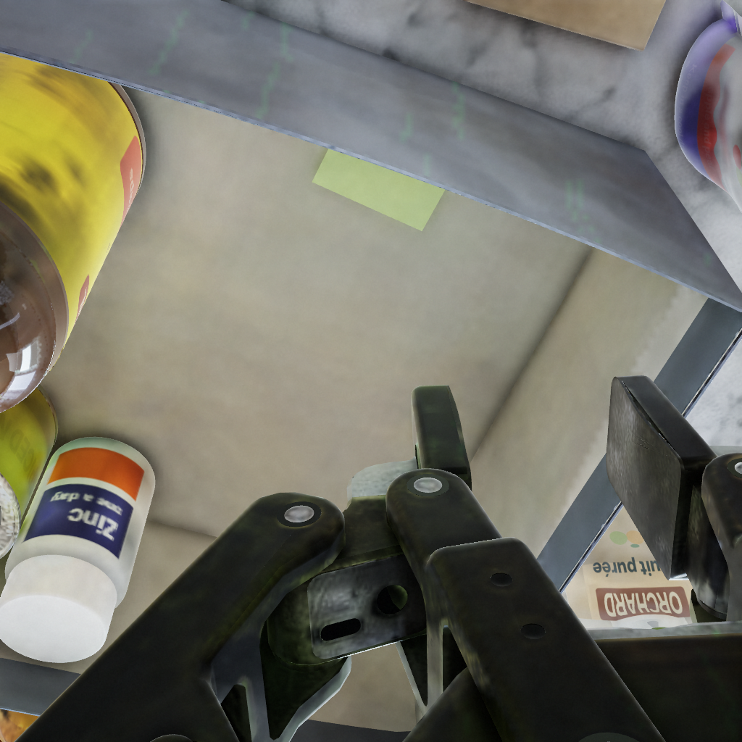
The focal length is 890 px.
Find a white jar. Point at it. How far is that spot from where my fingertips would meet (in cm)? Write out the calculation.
Where the fingertips would meet: pixel (525, 426), depth ~ 17.2 cm
White jar: pixel (98, 521), depth ~ 38.6 cm
Ahead = object depth - fingertip depth = 38.6 - 17.2 = 21.4 cm
Right of the fingertips ~ -14.9 cm
Down from the fingertips ~ 5.5 cm
Total distance = sqrt(ahead**2 + right**2 + down**2) = sqrt(21.4**2 + (-14.9)**2 + 5.5**2) = 26.6 cm
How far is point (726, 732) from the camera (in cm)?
8.3
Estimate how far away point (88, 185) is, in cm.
27.1
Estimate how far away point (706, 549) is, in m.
0.130
